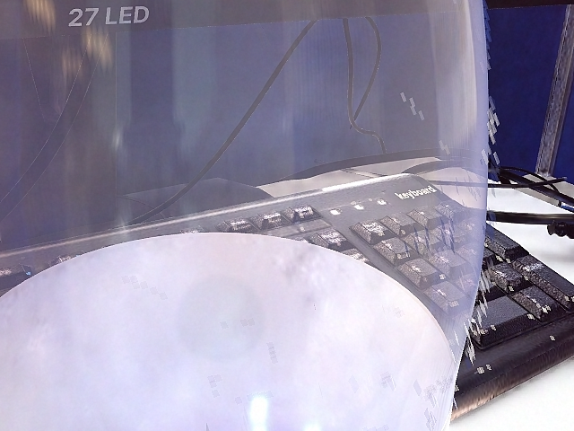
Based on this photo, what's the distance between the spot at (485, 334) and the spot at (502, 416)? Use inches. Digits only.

1.3

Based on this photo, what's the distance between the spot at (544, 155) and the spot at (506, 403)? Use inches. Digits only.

18.7

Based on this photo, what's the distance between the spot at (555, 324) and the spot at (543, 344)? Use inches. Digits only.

0.6

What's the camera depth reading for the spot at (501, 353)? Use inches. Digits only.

10.6

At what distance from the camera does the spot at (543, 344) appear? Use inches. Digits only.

11.0

